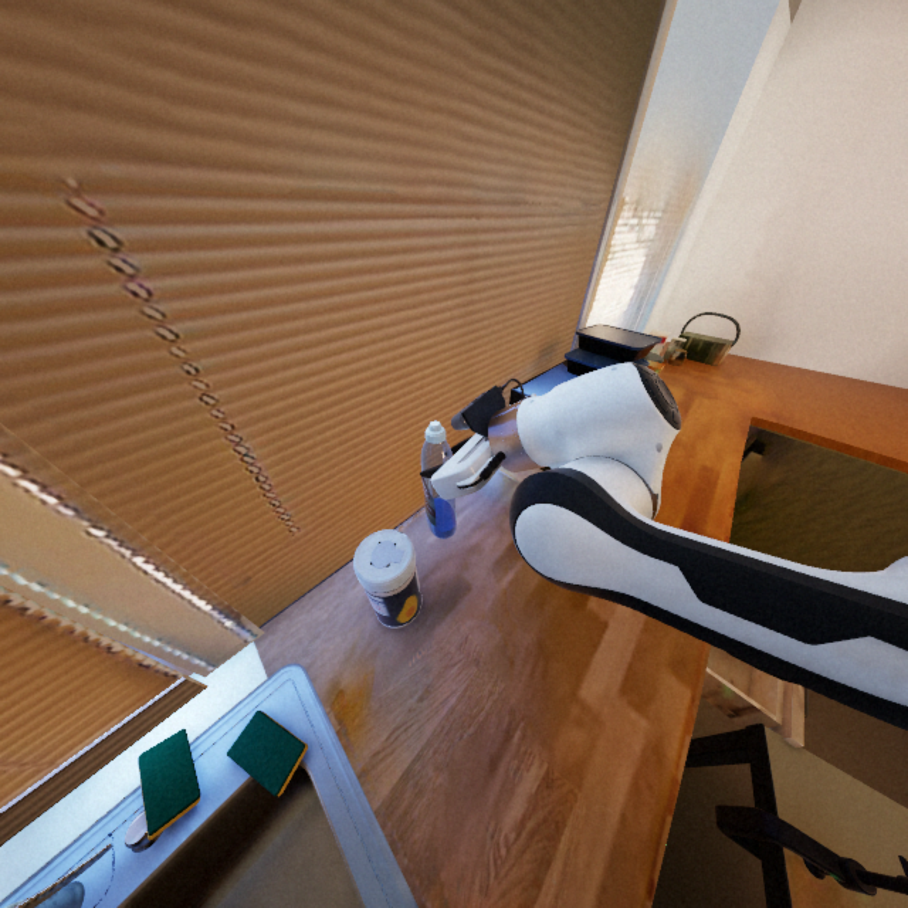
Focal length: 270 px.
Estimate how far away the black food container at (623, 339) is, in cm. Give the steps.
True span ≈ 23.1 cm
Opposite edges: (576, 333), (649, 352)
Apparent span = √((649 - 576)² + (352 - 333)²) = 75 px
Depth = focal length · true span / apparent span = 270 · 23.1 / 75 = 83.2 cm
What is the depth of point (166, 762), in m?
0.409
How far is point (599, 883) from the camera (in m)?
0.350
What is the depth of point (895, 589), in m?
0.134
